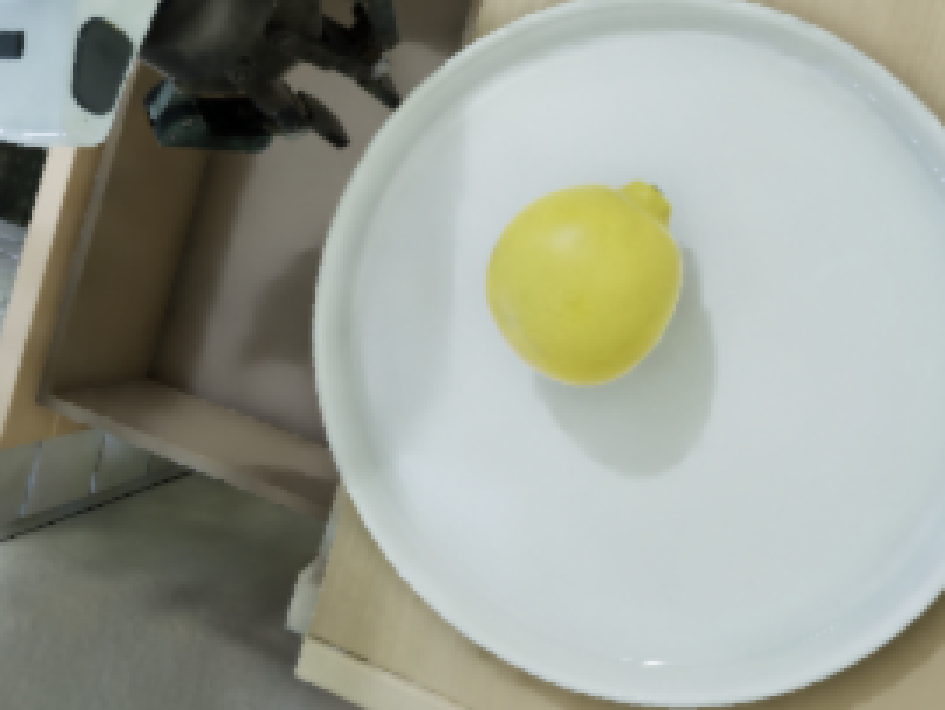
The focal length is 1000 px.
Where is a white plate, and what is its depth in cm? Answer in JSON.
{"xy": [680, 585], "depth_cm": 37.8}
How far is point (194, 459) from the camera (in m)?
0.544
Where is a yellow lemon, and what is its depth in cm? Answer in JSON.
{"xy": [610, 288], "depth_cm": 33.3}
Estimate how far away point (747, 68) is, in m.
0.380
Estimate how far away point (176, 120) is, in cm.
46.0
